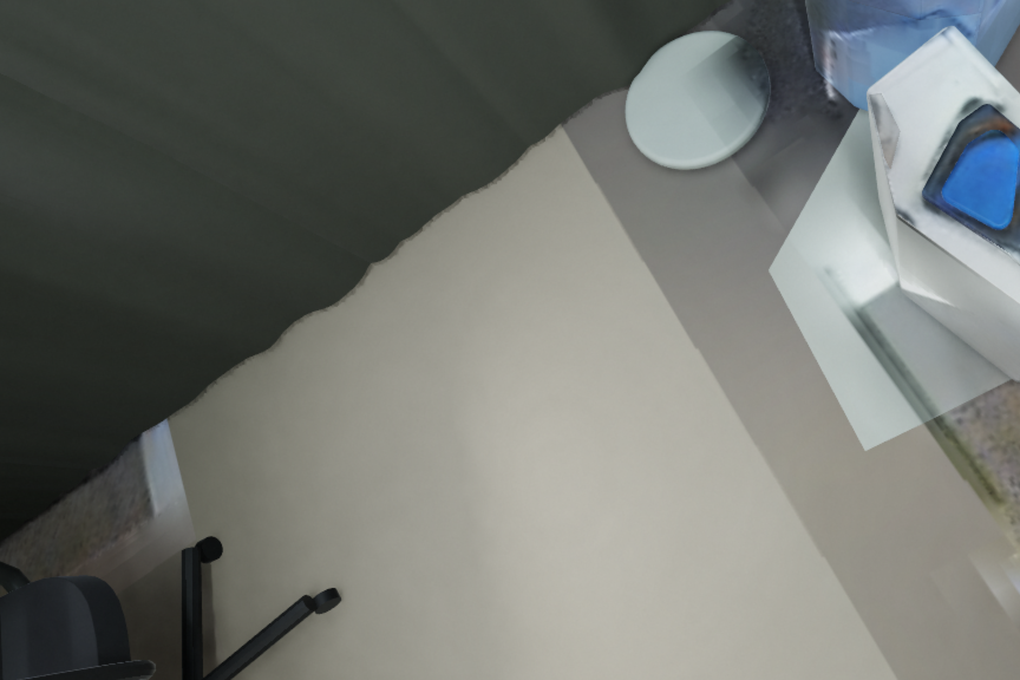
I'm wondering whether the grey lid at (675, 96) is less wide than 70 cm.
yes

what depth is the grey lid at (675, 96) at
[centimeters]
154

